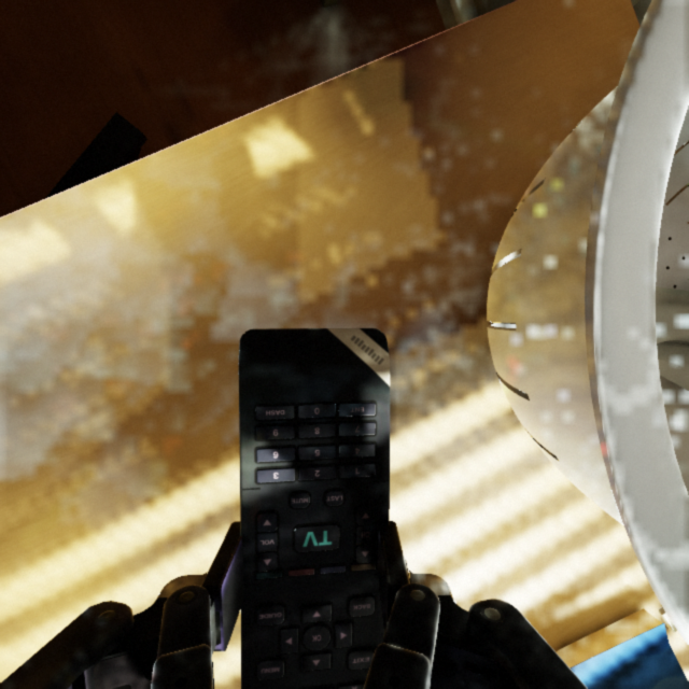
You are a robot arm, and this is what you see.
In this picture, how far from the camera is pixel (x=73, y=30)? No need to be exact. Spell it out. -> eighty-six centimetres
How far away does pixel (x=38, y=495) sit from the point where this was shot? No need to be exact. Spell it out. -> twenty-one centimetres
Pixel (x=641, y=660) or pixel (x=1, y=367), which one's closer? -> pixel (x=1, y=367)
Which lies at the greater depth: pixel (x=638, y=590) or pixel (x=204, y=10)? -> pixel (x=204, y=10)
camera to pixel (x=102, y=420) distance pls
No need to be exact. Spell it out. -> twenty-one centimetres
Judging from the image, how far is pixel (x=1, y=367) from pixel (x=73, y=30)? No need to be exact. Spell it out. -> one hundred two centimetres
